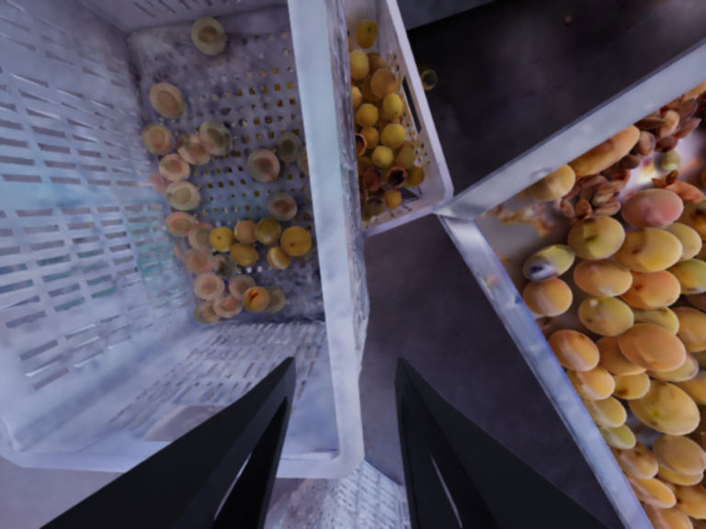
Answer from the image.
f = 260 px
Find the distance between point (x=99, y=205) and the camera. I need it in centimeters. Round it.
34
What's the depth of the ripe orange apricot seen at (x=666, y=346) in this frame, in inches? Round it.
10
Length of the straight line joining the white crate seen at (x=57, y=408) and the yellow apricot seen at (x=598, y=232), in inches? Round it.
23
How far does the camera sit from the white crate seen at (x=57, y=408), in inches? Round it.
11
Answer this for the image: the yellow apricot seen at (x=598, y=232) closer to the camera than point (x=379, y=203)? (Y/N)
Y
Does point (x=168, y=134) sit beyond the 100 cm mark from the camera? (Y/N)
N
